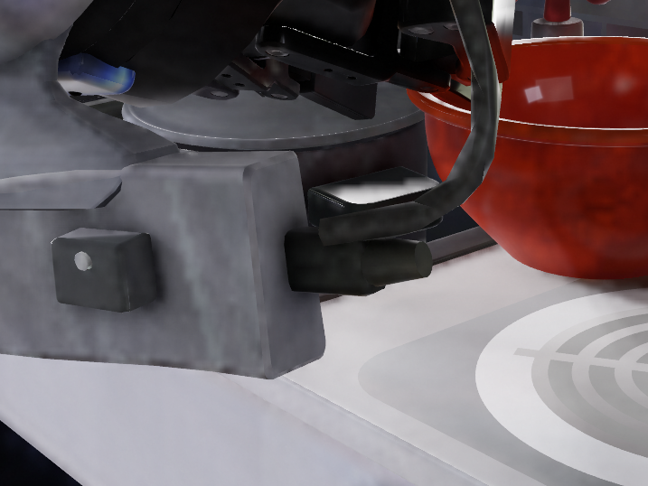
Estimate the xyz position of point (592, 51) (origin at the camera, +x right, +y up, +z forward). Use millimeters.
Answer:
(85, 61, 440)

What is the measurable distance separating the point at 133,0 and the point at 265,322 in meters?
0.080

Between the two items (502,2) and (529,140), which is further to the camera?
(529,140)

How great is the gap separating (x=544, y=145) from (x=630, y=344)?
5.5 centimetres

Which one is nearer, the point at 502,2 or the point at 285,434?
the point at 502,2

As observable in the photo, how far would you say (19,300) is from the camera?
0.855ft

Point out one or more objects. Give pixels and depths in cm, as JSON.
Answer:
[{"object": "red bowl", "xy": [596, 158], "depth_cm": 35.1}]

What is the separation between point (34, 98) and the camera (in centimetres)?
26.5

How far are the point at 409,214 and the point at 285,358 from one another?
0.034m

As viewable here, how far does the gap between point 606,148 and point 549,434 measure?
0.083 meters

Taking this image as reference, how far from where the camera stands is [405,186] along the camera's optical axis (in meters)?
0.469

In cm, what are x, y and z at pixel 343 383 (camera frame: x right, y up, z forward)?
(0.5, -3.4, 33.3)

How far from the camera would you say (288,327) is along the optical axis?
0.236 meters

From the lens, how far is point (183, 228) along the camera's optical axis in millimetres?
237

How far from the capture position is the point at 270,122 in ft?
1.589

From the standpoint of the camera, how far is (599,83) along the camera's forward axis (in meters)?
0.442

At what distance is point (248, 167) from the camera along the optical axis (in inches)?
8.97

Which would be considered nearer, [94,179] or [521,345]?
[94,179]
